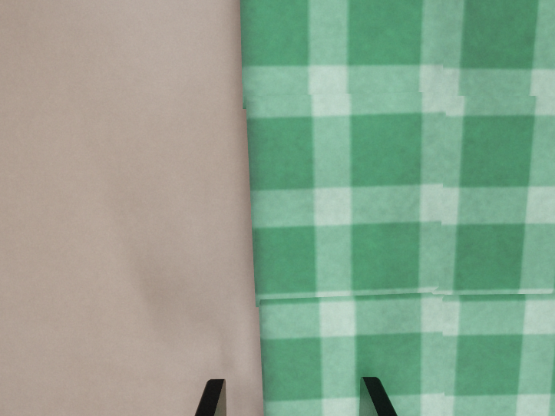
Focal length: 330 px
> Report the distance the point at (414, 75) lies ahead of the fingertips along the gripper's heading. Round it.
1 cm.
> How far above or below the gripper's pointing line is the point at (64, 328) in the wrist camera image? Round it.
Up by 2 cm.
> is it lined up with the point at (414, 75) within 5 cm or not
Reply YES or NO.
NO.
> I need to point straight at the point at (21, 34). How much left/right, how much up/down? Round it.
Left by 10 cm and up by 13 cm.
> Is the point at (64, 328) on the left or right of the gripper as seen in the photo?
Left.
